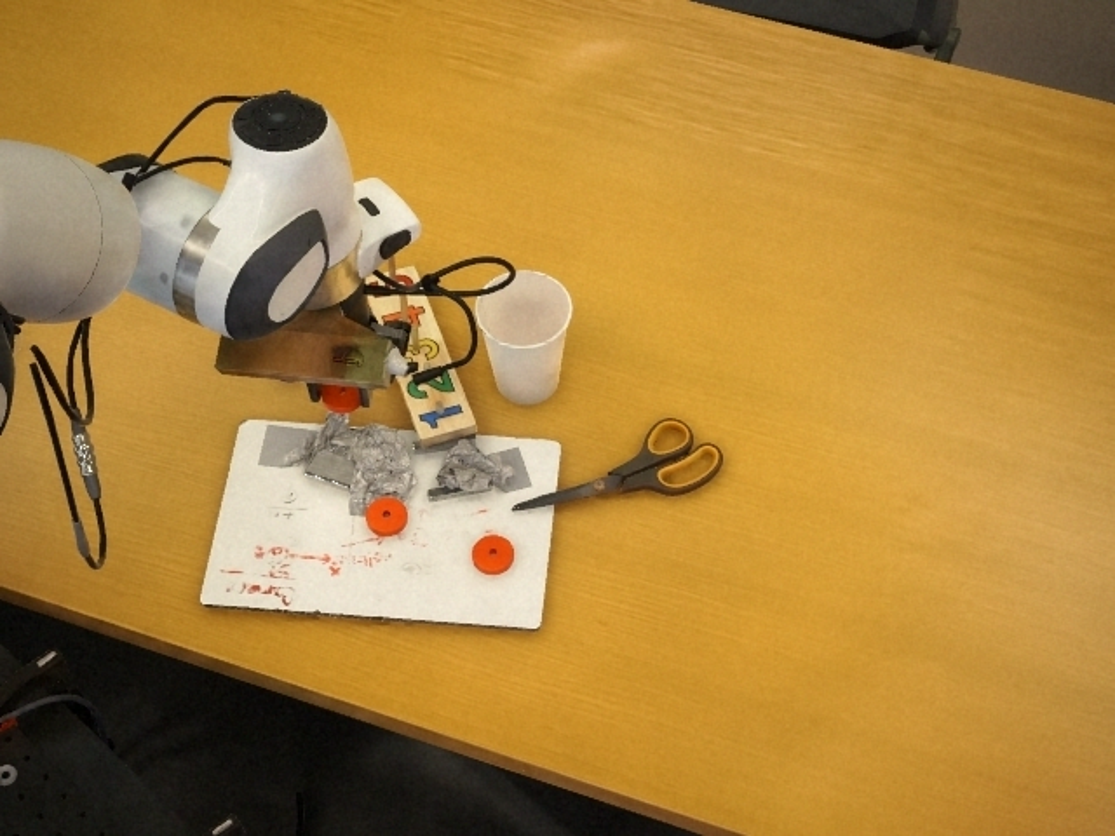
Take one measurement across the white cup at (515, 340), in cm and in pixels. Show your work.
Physical span ≈ 8.0 cm
Opposite edges: (487, 349), (567, 324)
Span in pixels = √((567 − 487)² + (349 − 324)²) = 84 px
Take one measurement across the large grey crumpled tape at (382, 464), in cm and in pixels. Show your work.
Physical span ≈ 10.2 cm
Opposite edges: (319, 433), (409, 494)
Span in pixels = √((409 − 319)² + (494 − 433)²) = 109 px
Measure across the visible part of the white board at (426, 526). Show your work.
Physical span ≈ 29.9 cm
Opposite edges: (219, 511), (550, 536)
Span in pixels = √((550 − 219)² + (536 − 511)²) = 332 px
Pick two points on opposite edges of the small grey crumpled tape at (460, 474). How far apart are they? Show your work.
Physical span ≈ 5.3 cm
Opposite edges: (442, 458), (495, 482)
Span in pixels = √((495 − 442)² + (482 − 458)²) = 58 px
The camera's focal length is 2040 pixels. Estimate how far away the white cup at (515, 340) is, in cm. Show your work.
Depth = focal length × physical span / span in pixels = 2040 × 8.0 / 84 = 194.3 cm
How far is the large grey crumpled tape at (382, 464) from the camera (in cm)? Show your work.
Depth = focal length × physical span / span in pixels = 2040 × 10.2 / 109 = 190.9 cm
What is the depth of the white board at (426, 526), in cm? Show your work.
Depth = focal length × physical span / span in pixels = 2040 × 29.9 / 332 = 183.7 cm
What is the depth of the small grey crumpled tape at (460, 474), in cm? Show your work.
Depth = focal length × physical span / span in pixels = 2040 × 5.3 / 58 = 186.4 cm
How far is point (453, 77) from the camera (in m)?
2.17
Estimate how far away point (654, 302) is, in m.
1.99
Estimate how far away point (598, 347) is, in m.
1.95
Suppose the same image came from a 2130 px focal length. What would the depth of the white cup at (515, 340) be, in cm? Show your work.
Depth = focal length × physical span / span in pixels = 2130 × 8.0 / 84 = 202.9 cm
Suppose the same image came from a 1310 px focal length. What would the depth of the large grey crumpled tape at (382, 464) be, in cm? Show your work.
Depth = focal length × physical span / span in pixels = 1310 × 10.2 / 109 = 122.6 cm
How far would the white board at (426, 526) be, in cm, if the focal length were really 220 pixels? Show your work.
Depth = focal length × physical span / span in pixels = 220 × 29.9 / 332 = 19.8 cm
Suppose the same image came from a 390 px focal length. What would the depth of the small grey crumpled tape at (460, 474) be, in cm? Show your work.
Depth = focal length × physical span / span in pixels = 390 × 5.3 / 58 = 35.6 cm
